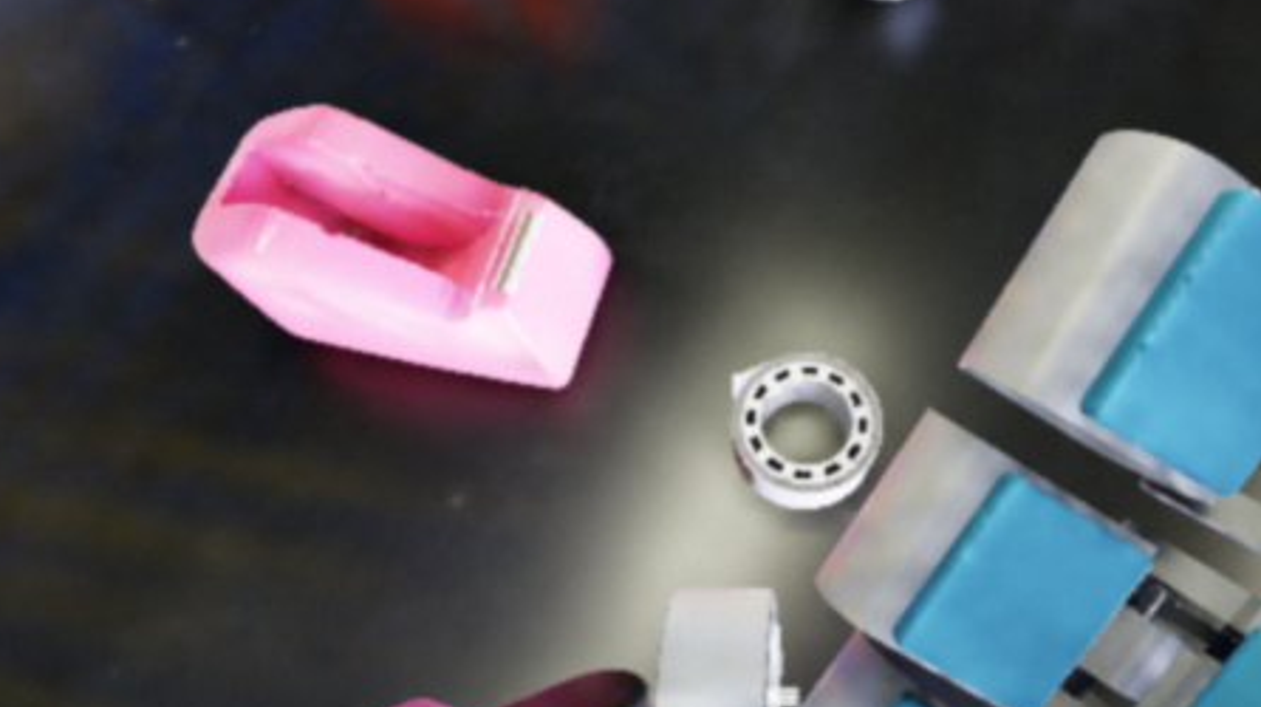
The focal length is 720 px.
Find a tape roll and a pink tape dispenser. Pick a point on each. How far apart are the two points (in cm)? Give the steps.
Tape roll: pixel (804, 383), depth ~ 20.1 cm
Pink tape dispenser: pixel (332, 247), depth ~ 18.8 cm
Offset across the image ~ 12.9 cm
Depth offset = 20.1 - 18.8 = 1.3 cm
Distance = sqrt(offset across the image**2 + depth offset**2) = sqrt(12.9**2 + 1.3**2) = 13.0 cm
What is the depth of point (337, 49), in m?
0.27
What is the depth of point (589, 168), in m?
0.24
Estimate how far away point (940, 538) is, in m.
0.08
